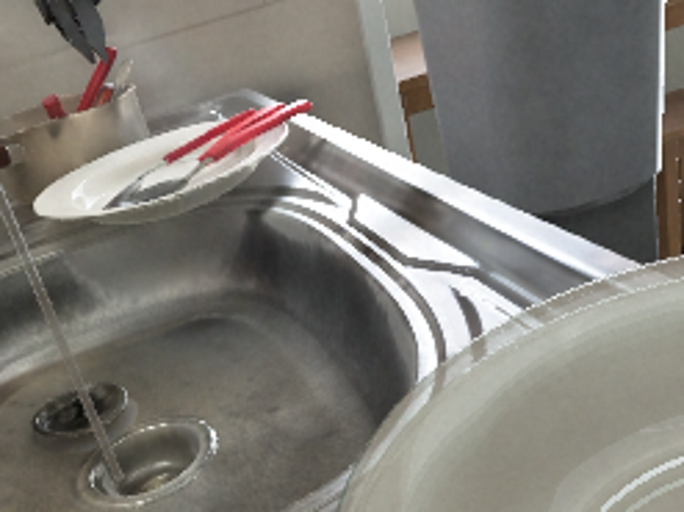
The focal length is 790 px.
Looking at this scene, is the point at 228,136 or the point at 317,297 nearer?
the point at 317,297

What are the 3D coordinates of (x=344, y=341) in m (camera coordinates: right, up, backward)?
(0.001, -0.058, -0.524)

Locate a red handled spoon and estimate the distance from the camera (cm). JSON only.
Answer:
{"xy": [281, 117], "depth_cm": 70.9}

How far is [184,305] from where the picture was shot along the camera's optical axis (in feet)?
2.205

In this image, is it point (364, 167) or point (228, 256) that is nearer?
point (364, 167)

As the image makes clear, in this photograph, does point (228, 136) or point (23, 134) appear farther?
point (23, 134)

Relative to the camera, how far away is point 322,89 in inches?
43.93

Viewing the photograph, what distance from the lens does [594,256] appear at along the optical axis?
385 millimetres

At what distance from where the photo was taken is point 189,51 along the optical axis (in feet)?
3.417

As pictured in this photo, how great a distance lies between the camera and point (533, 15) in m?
0.503

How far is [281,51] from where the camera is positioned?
3.550ft

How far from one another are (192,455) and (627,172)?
13.87 inches

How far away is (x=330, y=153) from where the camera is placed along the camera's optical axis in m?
0.686

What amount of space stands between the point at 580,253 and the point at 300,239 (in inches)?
9.73

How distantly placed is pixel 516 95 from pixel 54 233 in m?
0.415

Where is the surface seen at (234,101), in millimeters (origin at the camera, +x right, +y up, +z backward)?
(-140, 195, -1027)

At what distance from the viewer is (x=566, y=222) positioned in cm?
57.2

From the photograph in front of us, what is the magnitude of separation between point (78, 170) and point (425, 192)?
1.278ft
